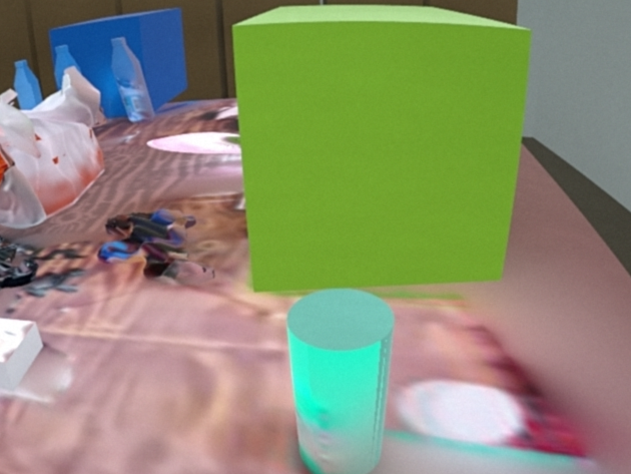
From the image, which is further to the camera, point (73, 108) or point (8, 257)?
point (73, 108)

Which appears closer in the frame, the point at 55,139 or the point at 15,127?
the point at 15,127

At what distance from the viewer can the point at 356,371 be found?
26.3 centimetres

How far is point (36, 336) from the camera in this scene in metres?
0.43

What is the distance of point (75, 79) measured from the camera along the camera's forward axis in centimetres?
79.1

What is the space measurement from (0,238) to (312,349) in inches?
21.27

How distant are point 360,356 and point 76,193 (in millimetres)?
638

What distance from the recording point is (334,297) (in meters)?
0.30

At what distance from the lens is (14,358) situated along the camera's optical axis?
1.273ft

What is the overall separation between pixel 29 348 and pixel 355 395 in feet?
1.01

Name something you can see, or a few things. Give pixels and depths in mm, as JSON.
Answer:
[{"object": "green container", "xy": [329, 369], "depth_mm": 263}]

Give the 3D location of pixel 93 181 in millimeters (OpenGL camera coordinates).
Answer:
(-365, 95, -819)

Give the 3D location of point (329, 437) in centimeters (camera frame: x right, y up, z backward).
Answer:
(0.8, -11.4, -28.8)

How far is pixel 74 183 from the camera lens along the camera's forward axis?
0.75m

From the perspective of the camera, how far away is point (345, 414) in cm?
27.7

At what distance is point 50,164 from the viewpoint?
70.4cm

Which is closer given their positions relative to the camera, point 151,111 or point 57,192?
point 57,192

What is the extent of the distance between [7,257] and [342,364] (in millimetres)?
495
